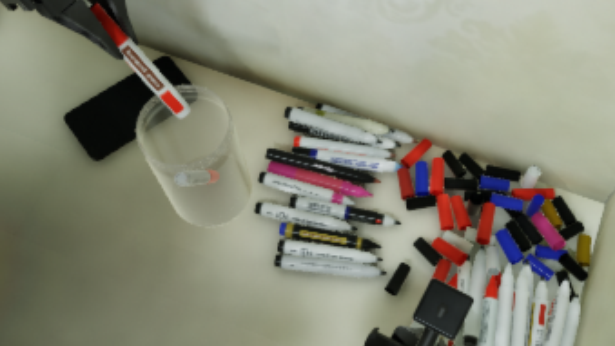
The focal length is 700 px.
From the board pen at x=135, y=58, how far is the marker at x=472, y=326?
450 mm

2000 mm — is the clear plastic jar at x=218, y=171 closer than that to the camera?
yes

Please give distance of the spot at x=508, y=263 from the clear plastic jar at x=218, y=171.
347 mm

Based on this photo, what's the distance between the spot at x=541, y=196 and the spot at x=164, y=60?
529 mm

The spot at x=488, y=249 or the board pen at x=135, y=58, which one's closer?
the board pen at x=135, y=58

